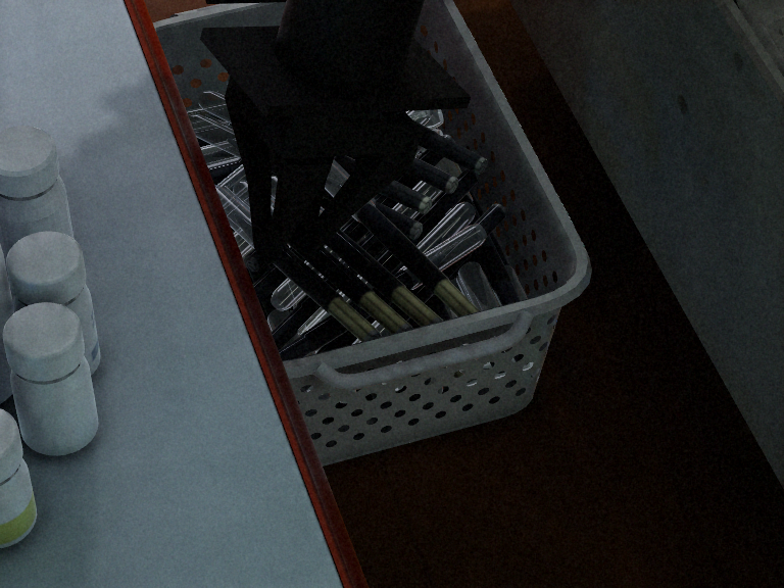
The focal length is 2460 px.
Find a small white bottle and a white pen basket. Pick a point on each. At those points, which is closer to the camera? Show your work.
Small white bottle: pixel (44, 414), depth ≈ 92.0 cm
White pen basket: pixel (411, 417), depth ≈ 114.6 cm
Comparison: 92.0 < 114.6
Closer to the camera: small white bottle
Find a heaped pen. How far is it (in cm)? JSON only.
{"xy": [458, 248], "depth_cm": 114.7}
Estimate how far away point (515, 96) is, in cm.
132.8
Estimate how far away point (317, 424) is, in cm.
112.5
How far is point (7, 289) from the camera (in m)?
0.930
